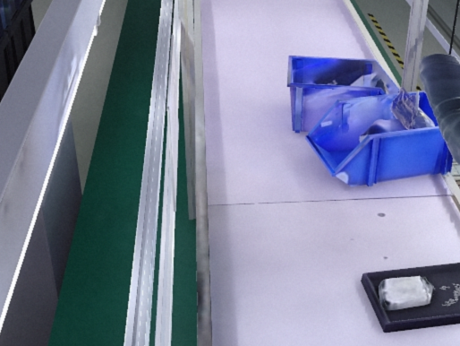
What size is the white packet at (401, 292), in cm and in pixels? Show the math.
Physical size ≈ 11.7 cm
Edge pixels: (379, 296), (434, 287)
Size in pixels = √((434 − 379)² + (296 − 287)²) = 56 px
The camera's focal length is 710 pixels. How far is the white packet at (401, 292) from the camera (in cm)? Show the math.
Depth = focal length × physical size / size in pixels = 710 × 11.7 / 56 = 148.3 cm
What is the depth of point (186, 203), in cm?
248.1
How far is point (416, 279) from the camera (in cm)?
144.7
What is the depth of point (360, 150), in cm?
171.3
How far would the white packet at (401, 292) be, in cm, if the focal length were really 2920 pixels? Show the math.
Depth = focal length × physical size / size in pixels = 2920 × 11.7 / 56 = 610.1 cm
